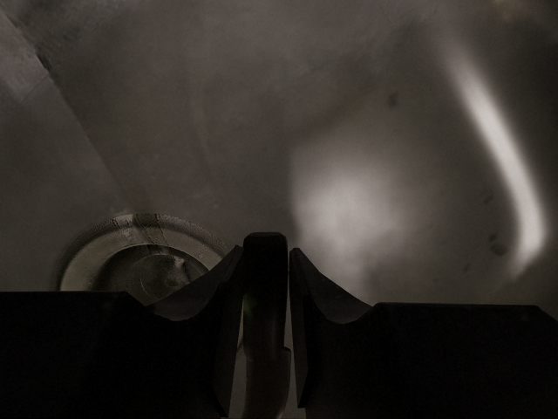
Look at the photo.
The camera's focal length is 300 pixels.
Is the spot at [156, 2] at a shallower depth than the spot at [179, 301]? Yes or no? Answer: No
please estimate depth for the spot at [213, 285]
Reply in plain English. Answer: About 0.094 metres from the camera.
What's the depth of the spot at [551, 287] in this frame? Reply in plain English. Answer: The camera is 0.176 metres from the spot at [551, 287].
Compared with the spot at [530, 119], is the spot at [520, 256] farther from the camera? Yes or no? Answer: Yes
